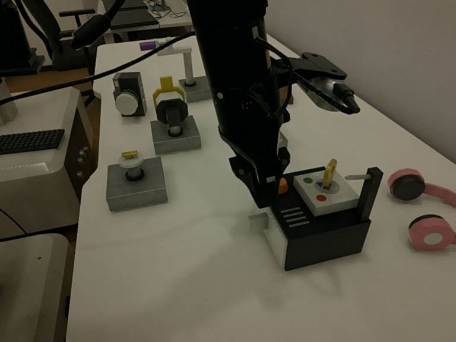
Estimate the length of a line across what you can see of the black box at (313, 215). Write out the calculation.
Actual size: about 14.7 cm
Edge pixels: (249, 231), (374, 200)
Size in the image = sqrt((374 - 249)^2 + (231 - 200)^2) = 129 px
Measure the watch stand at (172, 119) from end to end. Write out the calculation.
Actual size: about 10.9 cm
Edge pixels: (168, 92), (178, 151)
Size in the image = sqrt((178 - 168)^2 + (151 - 92)^2) = 60 px
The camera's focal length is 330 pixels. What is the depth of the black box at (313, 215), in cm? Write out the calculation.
Distance = focal length * actual size / size in the image = 330 * 14.7 / 129 = 37.6 cm
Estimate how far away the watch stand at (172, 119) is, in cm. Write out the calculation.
Distance = focal length * actual size / size in the image = 330 * 10.9 / 60 = 60.0 cm
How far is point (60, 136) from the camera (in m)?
1.273
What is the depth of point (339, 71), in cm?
29.2
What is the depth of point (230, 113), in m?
0.284
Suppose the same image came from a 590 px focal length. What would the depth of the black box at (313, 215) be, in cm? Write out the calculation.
Distance = focal length * actual size / size in the image = 590 * 14.7 / 129 = 67.2 cm
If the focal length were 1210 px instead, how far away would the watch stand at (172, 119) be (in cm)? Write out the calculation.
Distance = focal length * actual size / size in the image = 1210 * 10.9 / 60 = 219.8 cm
